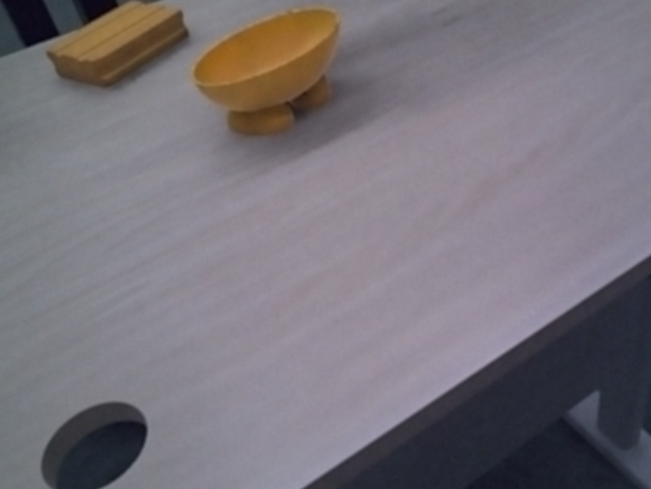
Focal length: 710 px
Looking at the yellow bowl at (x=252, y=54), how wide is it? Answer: 2.8 inches.
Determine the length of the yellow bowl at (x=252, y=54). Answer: 4.1 inches.
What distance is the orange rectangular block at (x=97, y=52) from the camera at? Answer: 24.0 inches.
